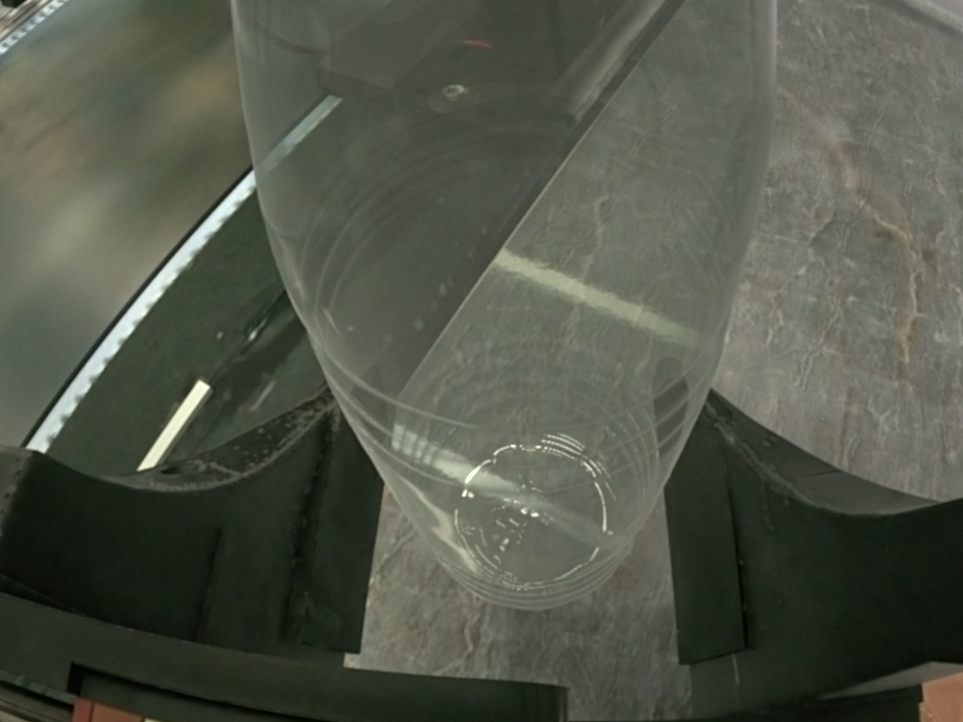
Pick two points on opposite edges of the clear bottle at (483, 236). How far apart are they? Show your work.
True size ≈ 4.8 cm
Endpoints: (267, 236), (751, 236)
Size in the image = 751 − 267 = 484 px
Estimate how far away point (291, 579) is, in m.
0.09
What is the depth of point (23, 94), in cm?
35.4
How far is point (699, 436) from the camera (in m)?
0.12
